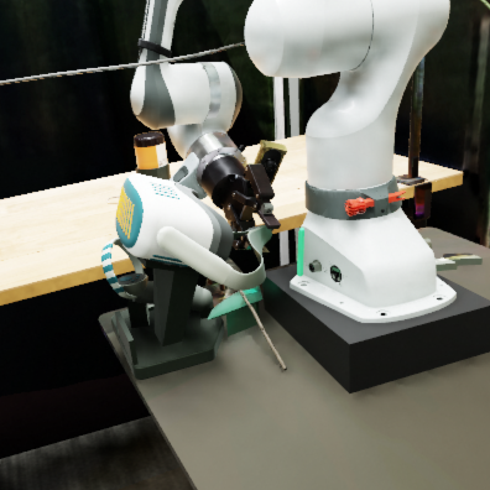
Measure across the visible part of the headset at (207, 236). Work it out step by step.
True size ≈ 20.7 cm
Endpoints: (117, 206), (261, 254)
Apparent size = sqrt((261 - 117)^2 + (254 - 206)^2) = 152 px
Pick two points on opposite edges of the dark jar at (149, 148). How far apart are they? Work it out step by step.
True size ≈ 8.2 cm
Endpoints: (147, 132), (153, 168)
Apparent size = sqrt((153 - 147)^2 + (168 - 132)^2) = 36 px
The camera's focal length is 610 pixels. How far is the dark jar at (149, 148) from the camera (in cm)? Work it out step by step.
Distance from the camera = focal length * true size / apparent size = 610 * 8.2 / 36 = 138.9 cm
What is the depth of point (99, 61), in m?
1.716
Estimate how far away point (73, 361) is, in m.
2.080
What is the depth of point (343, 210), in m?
0.767
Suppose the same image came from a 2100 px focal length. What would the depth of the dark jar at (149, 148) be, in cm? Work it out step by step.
Distance from the camera = focal length * true size / apparent size = 2100 * 8.2 / 36 = 478.3 cm
